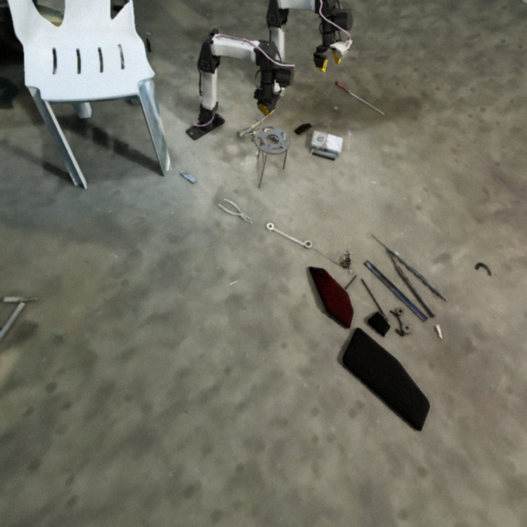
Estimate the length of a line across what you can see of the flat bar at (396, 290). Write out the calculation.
Real size ≈ 34.6 cm
Endpoints: (365, 261), (426, 320)
Size in pixels = √((426 - 365)² + (320 - 261)²) = 85 px
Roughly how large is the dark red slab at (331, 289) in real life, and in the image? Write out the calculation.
Real size ≈ 26.8 cm
Endpoints: (322, 268), (348, 328)
Size in pixels = √((348 - 322)² + (328 - 268)²) = 65 px
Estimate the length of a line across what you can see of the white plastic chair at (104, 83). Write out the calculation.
Real size ≈ 41.2 cm
Endpoints: (33, 99), (154, 73)
Size in pixels = √((154 - 33)² + (99 - 73)²) = 124 px
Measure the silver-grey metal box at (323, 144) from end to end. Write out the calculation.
Real size ≈ 15.5 cm
Endpoints: (310, 141), (340, 150)
Size in pixels = √((340 - 310)² + (150 - 141)²) = 31 px
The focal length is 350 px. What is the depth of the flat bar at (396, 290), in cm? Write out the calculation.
Depth = focal length · real size / size in pixels = 350 · 34.6 / 85 = 142.5 cm
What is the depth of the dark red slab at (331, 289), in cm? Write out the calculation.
Depth = focal length · real size / size in pixels = 350 · 26.8 / 65 = 144.3 cm
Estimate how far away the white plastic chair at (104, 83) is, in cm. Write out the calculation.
Depth = focal length · real size / size in pixels = 350 · 41.2 / 124 = 116.3 cm
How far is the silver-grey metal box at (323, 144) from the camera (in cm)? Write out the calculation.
Depth = focal length · real size / size in pixels = 350 · 15.5 / 31 = 175.0 cm
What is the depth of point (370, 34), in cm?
221.3
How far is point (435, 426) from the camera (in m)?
1.301
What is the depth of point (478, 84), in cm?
214.6
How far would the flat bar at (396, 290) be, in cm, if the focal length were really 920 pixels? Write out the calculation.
Depth = focal length · real size / size in pixels = 920 · 34.6 / 85 = 374.5 cm
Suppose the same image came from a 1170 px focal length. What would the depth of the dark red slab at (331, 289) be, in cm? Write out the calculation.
Depth = focal length · real size / size in pixels = 1170 · 26.8 / 65 = 482.4 cm
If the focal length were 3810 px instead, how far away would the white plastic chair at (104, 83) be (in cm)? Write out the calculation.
Depth = focal length · real size / size in pixels = 3810 · 41.2 / 124 = 1265.9 cm
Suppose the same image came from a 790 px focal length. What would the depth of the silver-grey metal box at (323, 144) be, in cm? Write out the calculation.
Depth = focal length · real size / size in pixels = 790 · 15.5 / 31 = 395.0 cm
